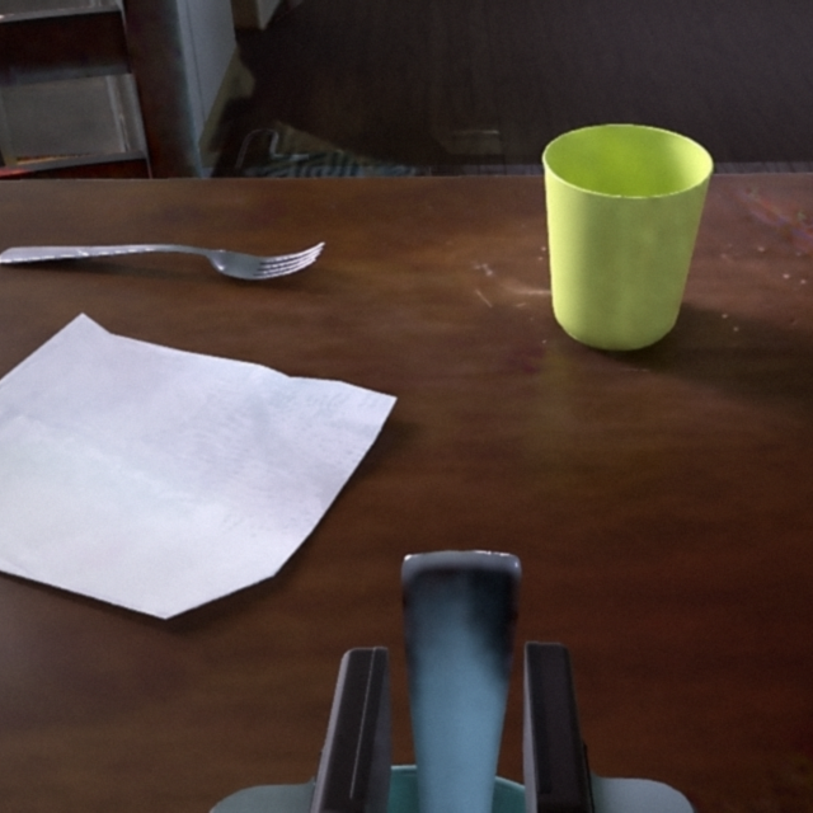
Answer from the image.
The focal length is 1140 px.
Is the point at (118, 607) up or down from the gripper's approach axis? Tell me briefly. Go down.
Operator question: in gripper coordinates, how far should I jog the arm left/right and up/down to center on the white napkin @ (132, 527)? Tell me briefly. Move 0.129 metres to the left and 0.097 metres down.
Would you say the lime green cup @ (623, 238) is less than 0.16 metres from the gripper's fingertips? No
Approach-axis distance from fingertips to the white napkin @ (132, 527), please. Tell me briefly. Looks like 0.250 metres.
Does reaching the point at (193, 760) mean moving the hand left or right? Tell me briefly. Left!
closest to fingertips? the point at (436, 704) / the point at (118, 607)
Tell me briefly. The point at (436, 704) — that one's closer.
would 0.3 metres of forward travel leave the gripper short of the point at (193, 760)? No
